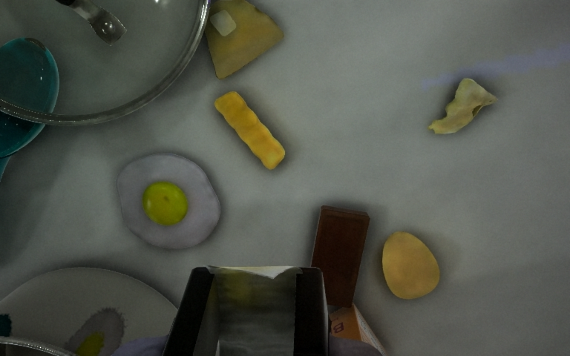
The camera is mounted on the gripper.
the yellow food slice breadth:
34mm
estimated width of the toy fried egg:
65mm
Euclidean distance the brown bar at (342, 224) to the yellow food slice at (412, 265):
55mm
